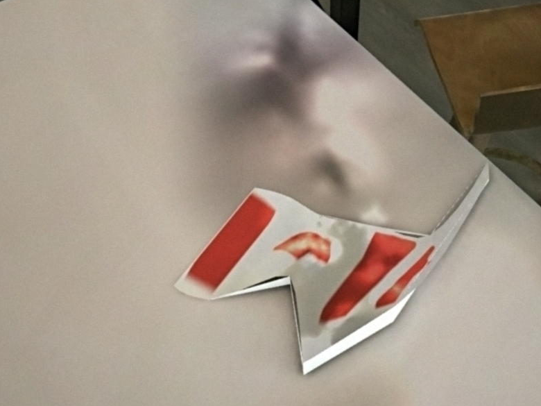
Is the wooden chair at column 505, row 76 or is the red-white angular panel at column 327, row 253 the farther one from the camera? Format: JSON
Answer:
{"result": "wooden chair"}
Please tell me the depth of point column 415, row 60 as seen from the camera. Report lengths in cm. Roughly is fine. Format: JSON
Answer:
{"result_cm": 239}
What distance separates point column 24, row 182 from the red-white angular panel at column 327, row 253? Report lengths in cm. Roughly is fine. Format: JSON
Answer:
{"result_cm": 36}
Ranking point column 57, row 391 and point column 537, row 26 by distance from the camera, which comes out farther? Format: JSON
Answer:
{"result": "point column 537, row 26"}
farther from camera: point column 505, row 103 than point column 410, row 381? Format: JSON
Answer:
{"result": true}
